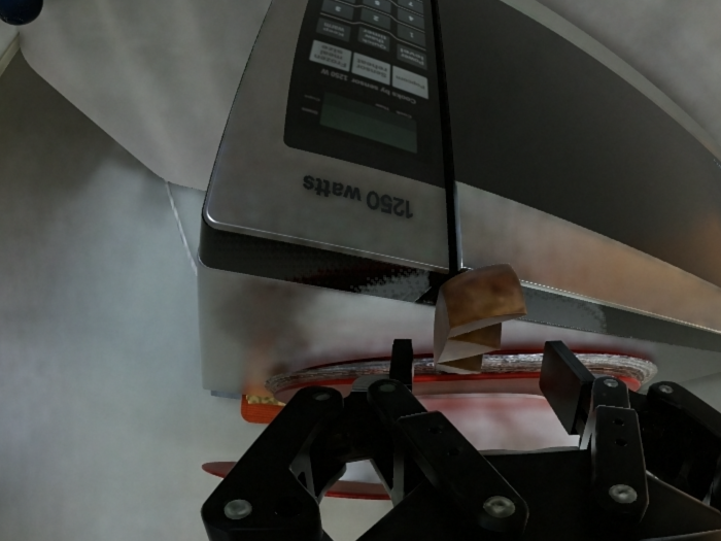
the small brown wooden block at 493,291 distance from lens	5.2 inches
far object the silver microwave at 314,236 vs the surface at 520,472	The silver microwave at 314,236
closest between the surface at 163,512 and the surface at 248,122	The surface at 248,122
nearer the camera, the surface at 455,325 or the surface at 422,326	The surface at 455,325
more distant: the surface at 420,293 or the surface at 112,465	The surface at 112,465
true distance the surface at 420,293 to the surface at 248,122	3.7 inches
